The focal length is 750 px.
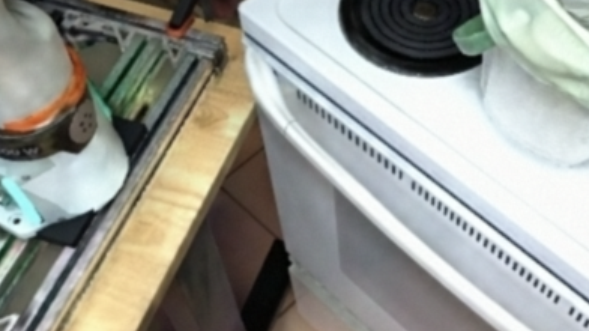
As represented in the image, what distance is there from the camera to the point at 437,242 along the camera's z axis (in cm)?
83.4

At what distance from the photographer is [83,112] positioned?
783mm

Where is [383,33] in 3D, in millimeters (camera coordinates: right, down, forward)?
(97, -142, 808)

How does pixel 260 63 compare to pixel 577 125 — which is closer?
pixel 577 125

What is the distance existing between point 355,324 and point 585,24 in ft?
2.643

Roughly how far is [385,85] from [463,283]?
219 mm

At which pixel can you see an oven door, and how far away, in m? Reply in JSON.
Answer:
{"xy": [484, 301], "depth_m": 0.702}

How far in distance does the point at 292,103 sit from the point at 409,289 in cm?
30.1

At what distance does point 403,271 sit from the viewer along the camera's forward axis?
3.188 feet

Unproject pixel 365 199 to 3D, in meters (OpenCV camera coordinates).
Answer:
(0.074, 0.035, 0.776)

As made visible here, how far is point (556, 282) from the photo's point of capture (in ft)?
2.259

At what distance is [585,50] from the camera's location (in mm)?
526

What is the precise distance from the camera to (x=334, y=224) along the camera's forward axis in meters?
1.065

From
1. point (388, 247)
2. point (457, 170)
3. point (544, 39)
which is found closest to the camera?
point (544, 39)

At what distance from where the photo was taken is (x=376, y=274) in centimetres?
106.0

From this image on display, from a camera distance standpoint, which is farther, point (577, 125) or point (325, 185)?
point (325, 185)

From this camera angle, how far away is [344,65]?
2.623 ft

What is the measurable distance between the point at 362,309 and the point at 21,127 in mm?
657
